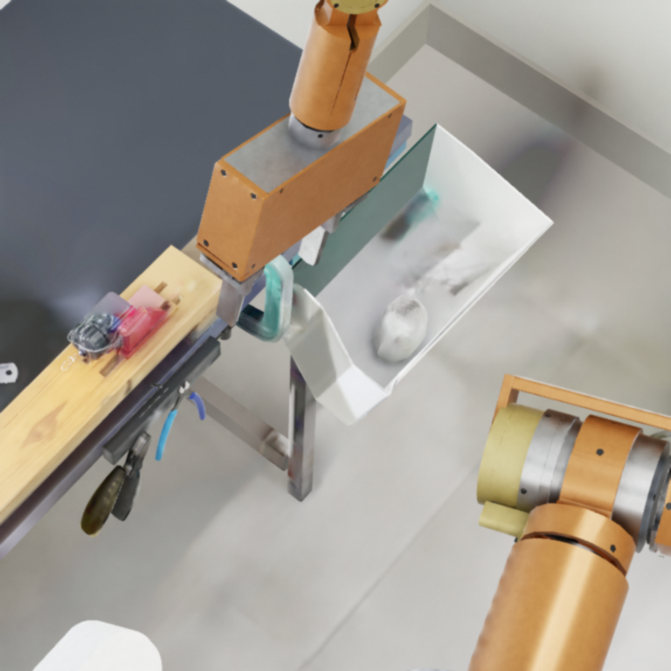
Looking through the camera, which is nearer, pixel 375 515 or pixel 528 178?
pixel 375 515

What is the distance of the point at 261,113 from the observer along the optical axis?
2009mm

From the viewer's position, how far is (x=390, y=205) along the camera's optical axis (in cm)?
211.7

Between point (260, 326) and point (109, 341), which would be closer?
point (109, 341)

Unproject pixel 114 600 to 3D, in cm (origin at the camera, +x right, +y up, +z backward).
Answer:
(-28.2, -33.8, -261.6)

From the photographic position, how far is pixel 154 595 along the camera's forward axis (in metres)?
2.62

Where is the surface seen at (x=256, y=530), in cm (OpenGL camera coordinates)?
(-10.3, -25.4, -267.2)

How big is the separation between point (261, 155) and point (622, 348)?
5.032 ft

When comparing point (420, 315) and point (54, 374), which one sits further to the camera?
point (420, 315)

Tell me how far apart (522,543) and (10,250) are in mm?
750

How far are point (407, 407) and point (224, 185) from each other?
143.6cm

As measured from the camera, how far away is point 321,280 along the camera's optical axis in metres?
2.08

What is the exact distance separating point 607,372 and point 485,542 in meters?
0.31

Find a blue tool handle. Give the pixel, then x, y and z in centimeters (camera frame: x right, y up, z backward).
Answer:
(160, 450), at (-16.4, -10.7, -191.7)

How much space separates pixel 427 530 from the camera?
105.48 inches

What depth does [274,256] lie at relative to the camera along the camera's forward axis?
4.656ft

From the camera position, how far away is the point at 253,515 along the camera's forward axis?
2683 millimetres

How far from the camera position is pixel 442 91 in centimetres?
304.2
